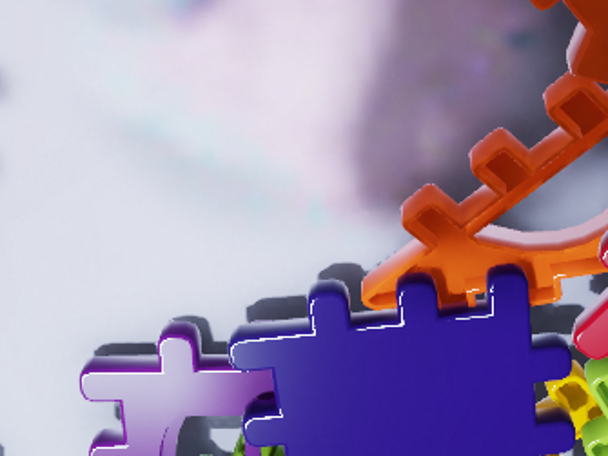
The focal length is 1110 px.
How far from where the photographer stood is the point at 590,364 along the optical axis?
0.18 metres

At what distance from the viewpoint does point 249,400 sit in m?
0.19

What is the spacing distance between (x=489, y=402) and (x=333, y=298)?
31 millimetres

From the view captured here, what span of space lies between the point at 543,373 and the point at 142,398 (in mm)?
66

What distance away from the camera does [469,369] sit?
17.6 centimetres

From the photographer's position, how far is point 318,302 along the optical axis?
17.3 centimetres

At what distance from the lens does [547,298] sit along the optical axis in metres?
0.17

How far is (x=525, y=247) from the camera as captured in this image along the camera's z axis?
169 mm

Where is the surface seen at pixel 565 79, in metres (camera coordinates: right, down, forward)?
(0.036, -0.021, 0.153)

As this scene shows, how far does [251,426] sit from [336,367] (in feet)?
0.06

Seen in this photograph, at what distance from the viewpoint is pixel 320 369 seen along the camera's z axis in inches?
6.99

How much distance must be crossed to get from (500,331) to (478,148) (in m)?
0.03

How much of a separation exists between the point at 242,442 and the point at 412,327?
0.04 m

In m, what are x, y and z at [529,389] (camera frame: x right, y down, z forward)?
(0.036, 0.026, 0.177)

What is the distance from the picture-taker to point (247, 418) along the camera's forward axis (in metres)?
0.18

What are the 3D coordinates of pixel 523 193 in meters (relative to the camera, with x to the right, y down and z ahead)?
(0.032, -0.005, 0.161)

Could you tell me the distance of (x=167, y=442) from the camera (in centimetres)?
19.2
